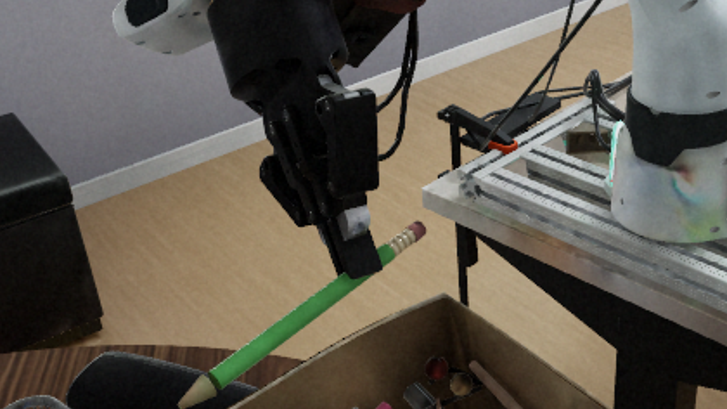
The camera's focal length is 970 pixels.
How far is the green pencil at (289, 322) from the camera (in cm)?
54.2
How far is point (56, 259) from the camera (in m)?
2.140
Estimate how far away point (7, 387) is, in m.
0.707
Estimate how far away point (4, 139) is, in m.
2.247
